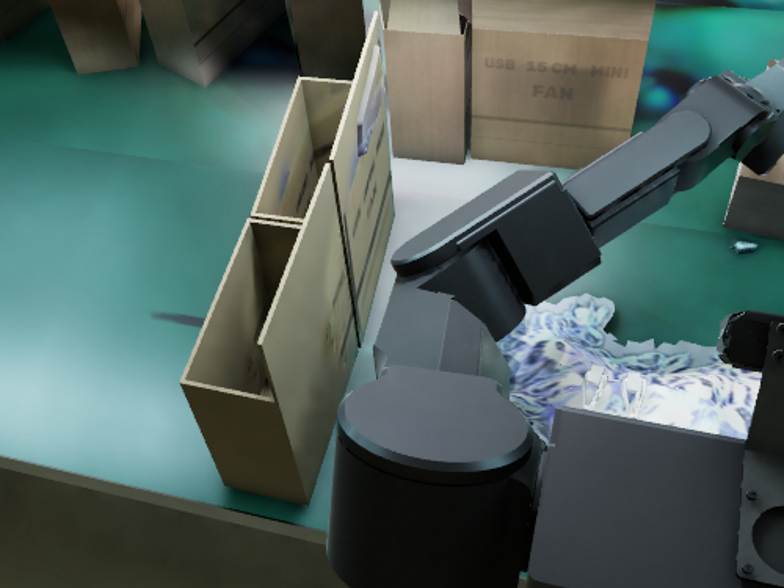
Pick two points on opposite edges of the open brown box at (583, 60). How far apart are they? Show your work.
True span ≈ 19.3 cm
Endpoints: (472, 61), (644, 60)
Apparent span = √((644 − 472)² + (61 − 60)²) = 172 px
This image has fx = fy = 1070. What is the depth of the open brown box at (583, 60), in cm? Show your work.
Distance = focal length × true span / apparent span = 1070 × 19.3 / 172 = 120.1 cm
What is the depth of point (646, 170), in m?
0.986
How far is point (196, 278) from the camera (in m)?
1.383
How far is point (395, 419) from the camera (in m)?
0.652
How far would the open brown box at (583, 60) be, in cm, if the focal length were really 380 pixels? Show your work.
Distance = focal length × true span / apparent span = 380 × 19.3 / 172 = 42.6 cm
